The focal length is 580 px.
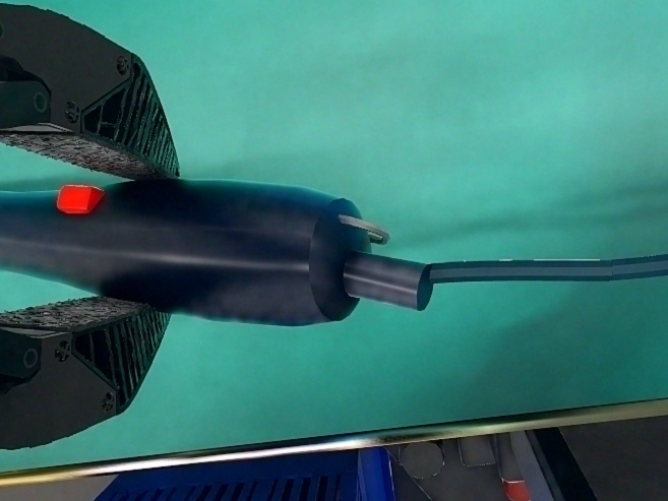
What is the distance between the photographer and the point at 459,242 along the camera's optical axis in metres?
0.245

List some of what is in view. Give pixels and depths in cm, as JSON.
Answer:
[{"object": "dark screwdriver cord", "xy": [581, 268], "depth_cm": 13.9}, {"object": "dark electric screwdriver", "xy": [312, 246], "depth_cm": 13.7}]

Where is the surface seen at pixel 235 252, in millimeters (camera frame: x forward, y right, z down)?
(143, -24, 1)

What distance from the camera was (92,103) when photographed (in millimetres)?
134

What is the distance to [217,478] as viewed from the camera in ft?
2.673

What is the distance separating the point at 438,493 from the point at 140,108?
693 mm

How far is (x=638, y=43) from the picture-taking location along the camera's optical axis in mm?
222

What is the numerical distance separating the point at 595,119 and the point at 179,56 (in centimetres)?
17.1

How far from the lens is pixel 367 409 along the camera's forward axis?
26.5 centimetres

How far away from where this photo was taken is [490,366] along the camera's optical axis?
254 millimetres

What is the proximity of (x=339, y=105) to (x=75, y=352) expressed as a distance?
5.83 inches

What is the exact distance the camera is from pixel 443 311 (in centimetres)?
25.2

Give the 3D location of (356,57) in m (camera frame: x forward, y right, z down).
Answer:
(0.234, 0.009, -0.078)

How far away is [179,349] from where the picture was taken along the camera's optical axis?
0.879 ft

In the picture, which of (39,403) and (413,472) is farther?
(413,472)

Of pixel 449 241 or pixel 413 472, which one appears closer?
pixel 449 241

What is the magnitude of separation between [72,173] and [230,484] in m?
0.648

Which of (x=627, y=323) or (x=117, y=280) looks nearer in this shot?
(x=117, y=280)
